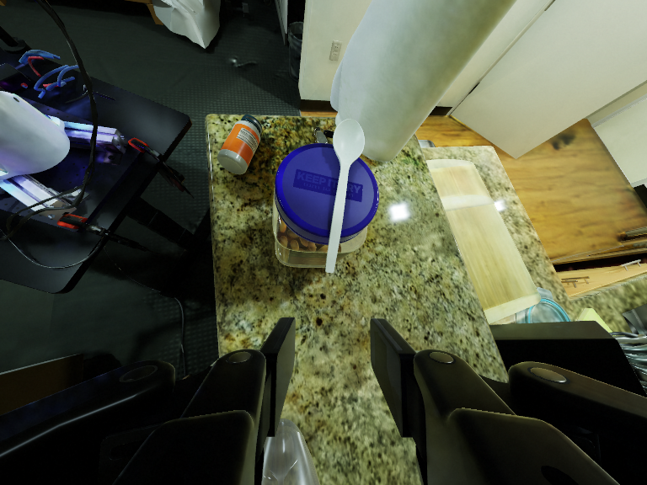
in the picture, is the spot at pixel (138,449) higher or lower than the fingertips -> Lower.
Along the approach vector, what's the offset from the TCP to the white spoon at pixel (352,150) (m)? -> ~0.119 m.
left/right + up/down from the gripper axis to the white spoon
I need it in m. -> 0.029 m to the right and 0.157 m up.
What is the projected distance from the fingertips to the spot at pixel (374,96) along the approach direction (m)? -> ~0.233 m.
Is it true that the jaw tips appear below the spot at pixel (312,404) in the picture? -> No.
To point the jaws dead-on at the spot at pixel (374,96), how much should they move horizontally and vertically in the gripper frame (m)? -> 0.086 m to the right and 0.317 m up.
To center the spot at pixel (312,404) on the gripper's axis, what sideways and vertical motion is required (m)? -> 0.020 m to the left and 0.187 m down.
